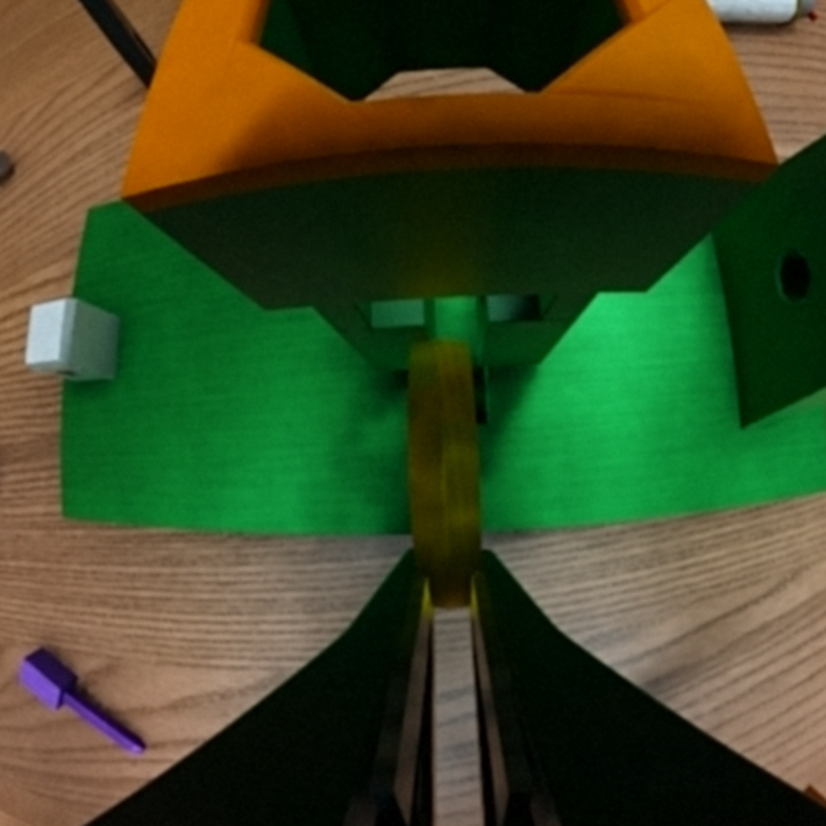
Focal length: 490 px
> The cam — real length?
4.6 cm
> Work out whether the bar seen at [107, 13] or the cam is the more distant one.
The bar
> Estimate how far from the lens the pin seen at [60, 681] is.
12.9 cm
